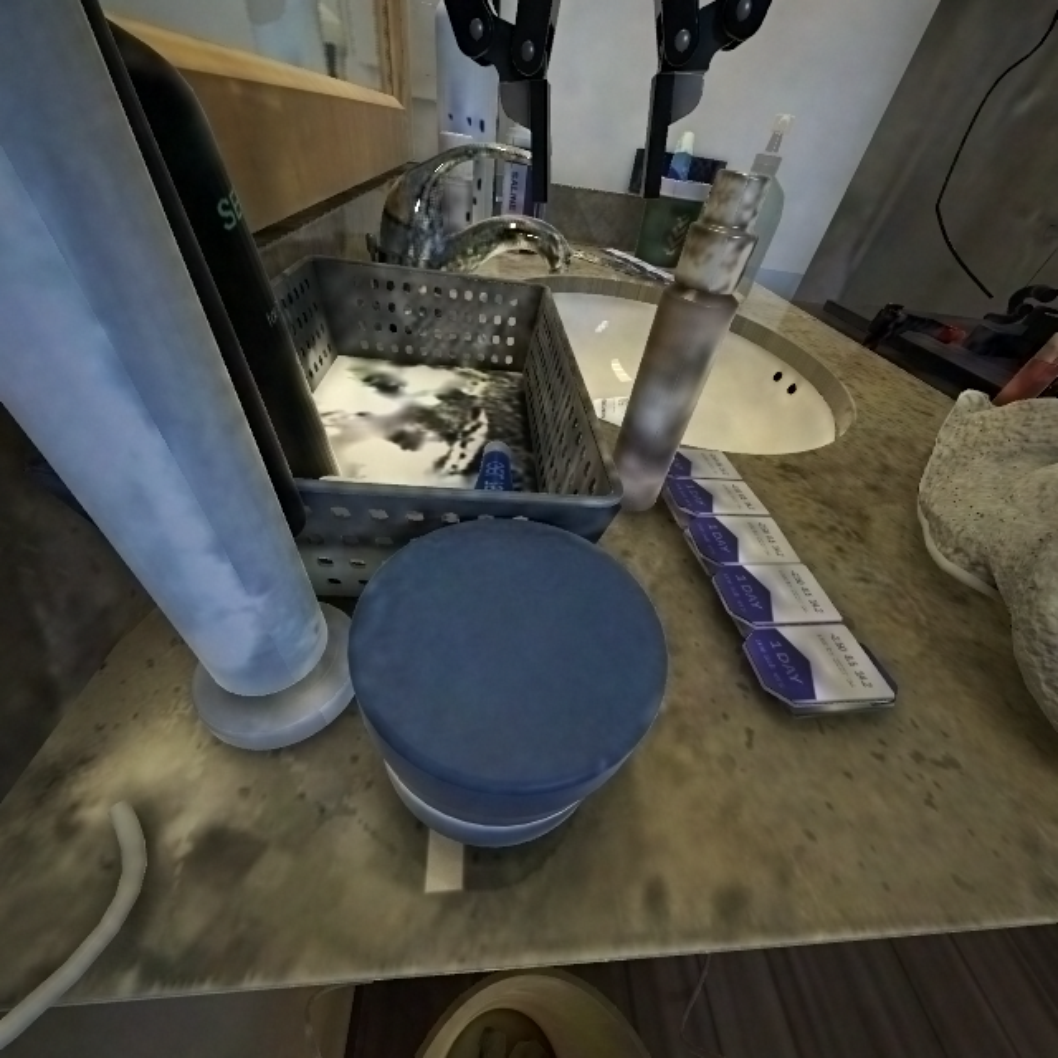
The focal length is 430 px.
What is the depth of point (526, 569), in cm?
10.5
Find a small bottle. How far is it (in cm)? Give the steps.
Pixel: (650, 437)
Opposite edges: (634, 383), (694, 408)
Apparent size = √((694 − 634)² + (408 − 383)²) = 65 px
Physical size ≈ 2.7 cm
Distance from the camera = focal length × physical size ÷ apparent size = 430 × 2.7 ÷ 65 = 17.9 cm
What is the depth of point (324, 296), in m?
0.275
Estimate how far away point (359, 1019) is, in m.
0.566
